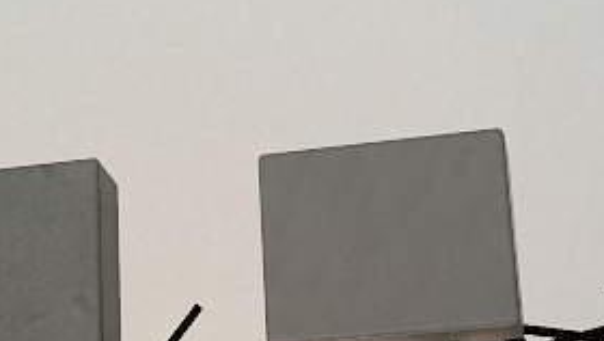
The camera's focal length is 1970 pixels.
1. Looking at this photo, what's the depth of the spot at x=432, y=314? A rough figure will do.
1.12 m.
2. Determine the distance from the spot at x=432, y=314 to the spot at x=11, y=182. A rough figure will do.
0.27 m.
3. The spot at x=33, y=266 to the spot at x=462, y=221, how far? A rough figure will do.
0.26 m.
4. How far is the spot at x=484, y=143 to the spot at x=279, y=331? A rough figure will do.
0.16 m.
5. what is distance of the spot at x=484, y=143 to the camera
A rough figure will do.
1.15 m.
